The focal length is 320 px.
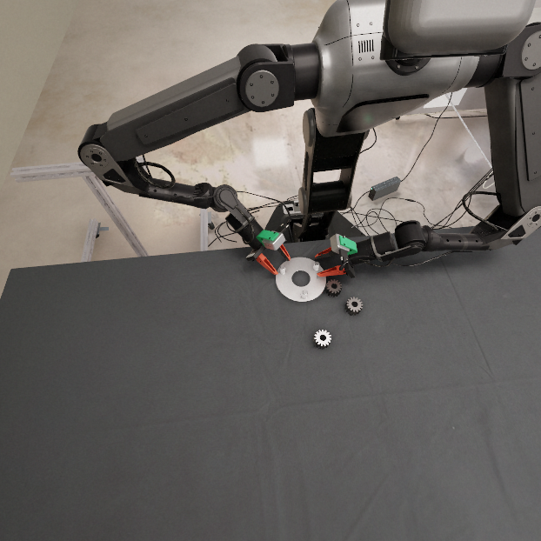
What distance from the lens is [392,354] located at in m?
0.765

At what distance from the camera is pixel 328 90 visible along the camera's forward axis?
56.7cm

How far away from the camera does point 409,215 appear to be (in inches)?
84.42

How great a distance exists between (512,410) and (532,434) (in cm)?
5.3

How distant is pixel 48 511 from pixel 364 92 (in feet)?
3.276

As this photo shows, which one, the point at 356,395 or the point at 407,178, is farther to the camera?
the point at 407,178

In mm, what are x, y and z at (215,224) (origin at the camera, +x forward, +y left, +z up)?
(2127, 373, 308)

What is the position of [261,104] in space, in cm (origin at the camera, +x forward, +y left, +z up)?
(57.5, 1.7, 30.2)

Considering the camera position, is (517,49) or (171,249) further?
(171,249)

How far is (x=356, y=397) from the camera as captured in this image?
0.719 metres

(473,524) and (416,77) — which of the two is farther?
(473,524)

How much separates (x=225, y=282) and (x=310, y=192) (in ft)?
1.592

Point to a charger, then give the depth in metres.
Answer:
[386, 189], 2.168 metres

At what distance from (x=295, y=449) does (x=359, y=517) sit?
16.6 centimetres

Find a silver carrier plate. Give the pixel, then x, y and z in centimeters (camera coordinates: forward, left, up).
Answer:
(290,290), at (84.6, -5.5, -5.2)

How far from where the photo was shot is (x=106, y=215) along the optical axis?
85.91 inches

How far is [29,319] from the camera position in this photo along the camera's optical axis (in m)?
0.824

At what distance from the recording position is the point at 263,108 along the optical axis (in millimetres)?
582

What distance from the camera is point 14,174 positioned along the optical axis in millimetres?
1203
